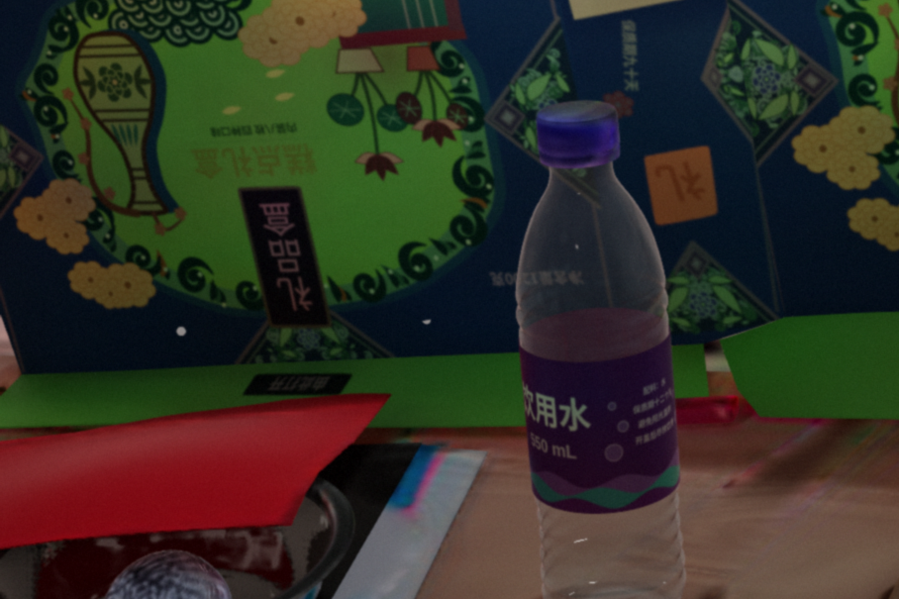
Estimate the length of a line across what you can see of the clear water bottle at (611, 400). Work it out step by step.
Real span ≈ 6.2 cm
Edge pixels: (524, 407), (675, 395)
Span in the image = √((675 − 524)² + (407 − 395)²) = 151 px
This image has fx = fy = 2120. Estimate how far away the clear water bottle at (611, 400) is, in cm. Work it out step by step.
Distance = focal length × real span ÷ span in the image = 2120 × 6.2 ÷ 151 = 87.0 cm
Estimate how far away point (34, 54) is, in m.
1.147
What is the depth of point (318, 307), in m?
1.172
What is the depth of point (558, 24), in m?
1.057
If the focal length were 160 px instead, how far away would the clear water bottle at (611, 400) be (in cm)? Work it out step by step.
Distance = focal length × real span ÷ span in the image = 160 × 6.2 ÷ 151 = 6.6 cm
